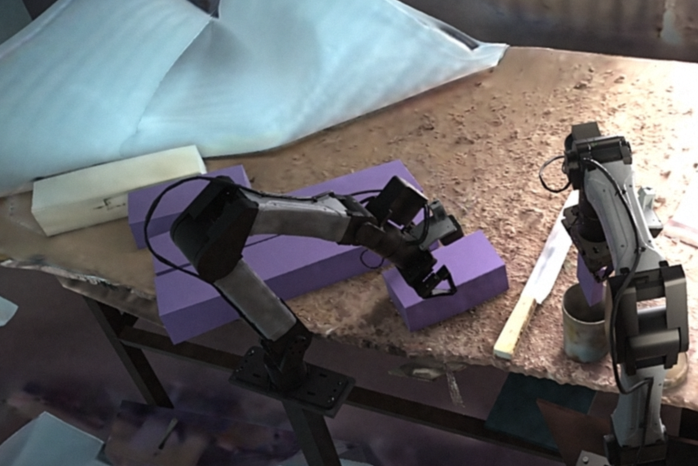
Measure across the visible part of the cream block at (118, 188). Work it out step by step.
Physical size ≈ 34.7 cm
Opposite edges: (31, 211), (204, 167)
Size in pixels = √((204 − 31)² + (211 − 167)²) = 179 px
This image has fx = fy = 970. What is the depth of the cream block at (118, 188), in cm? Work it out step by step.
Distance from the camera = focal length × physical size ÷ size in pixels = 970 × 34.7 ÷ 179 = 188.0 cm
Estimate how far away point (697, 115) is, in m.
2.055
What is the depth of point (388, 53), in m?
2.016
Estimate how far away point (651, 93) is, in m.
2.117
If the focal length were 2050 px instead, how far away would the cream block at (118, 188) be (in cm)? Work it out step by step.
Distance from the camera = focal length × physical size ÷ size in pixels = 2050 × 34.7 ÷ 179 = 397.4 cm
